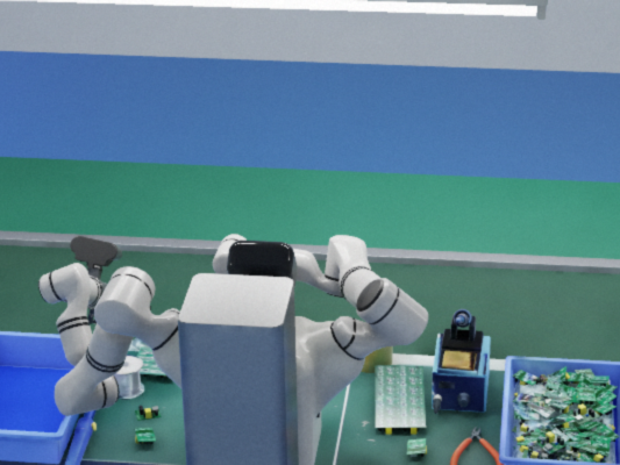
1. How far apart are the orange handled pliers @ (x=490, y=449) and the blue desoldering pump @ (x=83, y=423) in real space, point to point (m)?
about 0.80 m
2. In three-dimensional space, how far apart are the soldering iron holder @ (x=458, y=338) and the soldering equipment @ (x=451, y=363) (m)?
about 0.09 m
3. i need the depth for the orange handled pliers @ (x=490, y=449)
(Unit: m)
about 3.56 m
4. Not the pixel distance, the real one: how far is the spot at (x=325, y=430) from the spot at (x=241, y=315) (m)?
about 0.78 m
